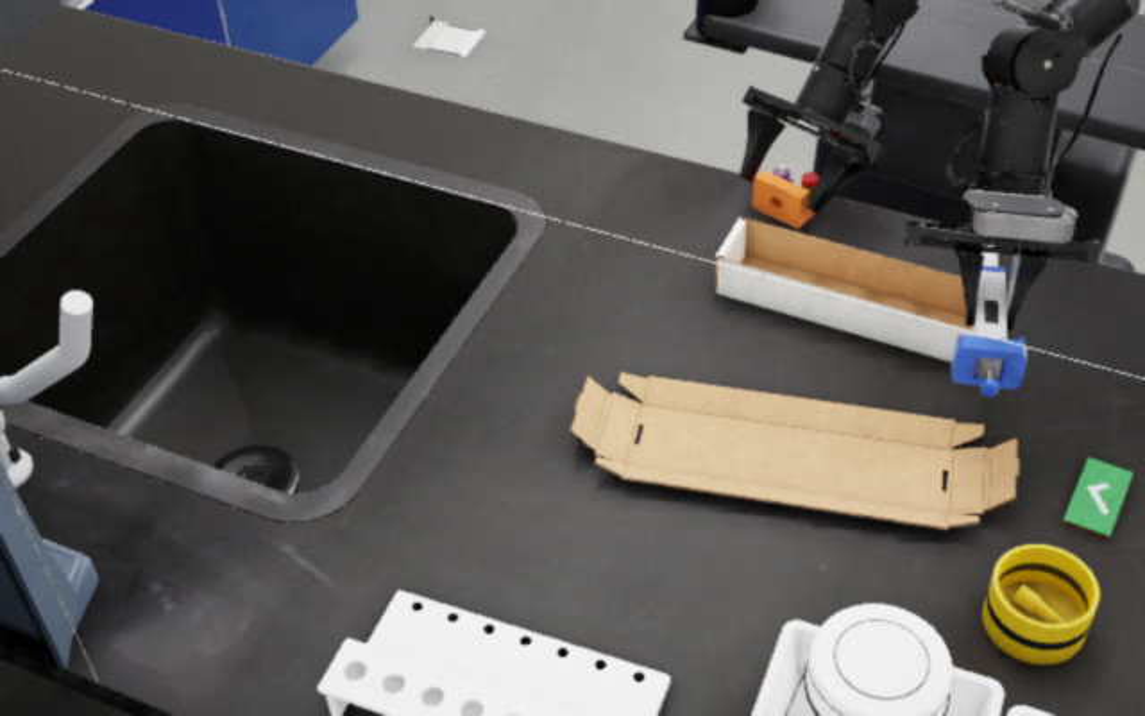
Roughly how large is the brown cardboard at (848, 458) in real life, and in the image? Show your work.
Real size ≈ 39.2 cm
Edge pixels: (574, 416), (1015, 485)
Apparent size = √((1015 - 574)² + (485 - 416)²) = 446 px
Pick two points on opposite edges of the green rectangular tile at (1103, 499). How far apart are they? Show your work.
Real size ≈ 4.0 cm
Edge pixels: (1075, 489), (1121, 506)
Apparent size = √((1121 - 1075)² + (506 - 489)²) = 49 px
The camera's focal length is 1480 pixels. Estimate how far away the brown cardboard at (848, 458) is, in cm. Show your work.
Depth = focal length × real size / apparent size = 1480 × 39.2 / 446 = 130.1 cm
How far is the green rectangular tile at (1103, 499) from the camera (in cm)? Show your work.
Depth = focal length × real size / apparent size = 1480 × 4.0 / 49 = 120.8 cm
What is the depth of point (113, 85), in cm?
179.5
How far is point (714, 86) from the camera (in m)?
3.283
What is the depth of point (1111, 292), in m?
1.484
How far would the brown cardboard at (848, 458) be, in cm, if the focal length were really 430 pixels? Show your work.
Depth = focal length × real size / apparent size = 430 × 39.2 / 446 = 37.8 cm
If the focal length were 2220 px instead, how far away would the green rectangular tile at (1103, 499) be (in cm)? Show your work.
Depth = focal length × real size / apparent size = 2220 × 4.0 / 49 = 181.2 cm
